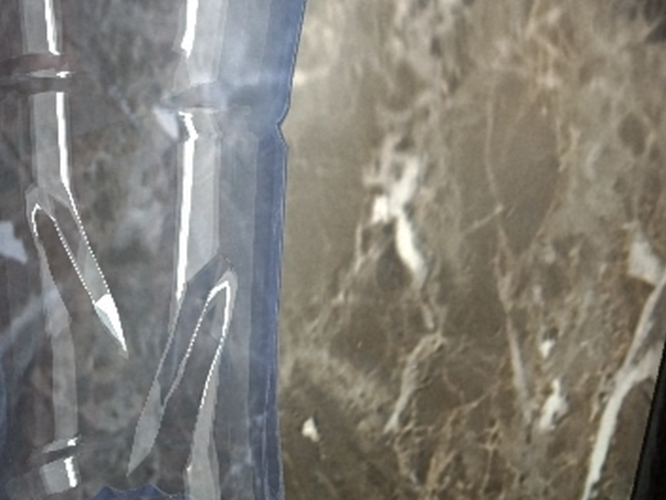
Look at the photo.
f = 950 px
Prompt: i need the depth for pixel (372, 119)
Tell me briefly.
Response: About 190 millimeters from the camera.

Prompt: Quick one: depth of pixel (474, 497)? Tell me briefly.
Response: 230 millimeters.

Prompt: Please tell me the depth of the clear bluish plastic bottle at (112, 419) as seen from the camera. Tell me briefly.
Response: Around 123 millimeters.

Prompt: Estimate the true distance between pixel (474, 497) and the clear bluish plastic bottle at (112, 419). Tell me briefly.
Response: The distance is about 130 millimeters.

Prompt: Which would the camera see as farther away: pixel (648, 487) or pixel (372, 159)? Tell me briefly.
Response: Pixel (648, 487), by depth.

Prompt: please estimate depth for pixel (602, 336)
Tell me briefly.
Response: About 237 millimeters from the camera.

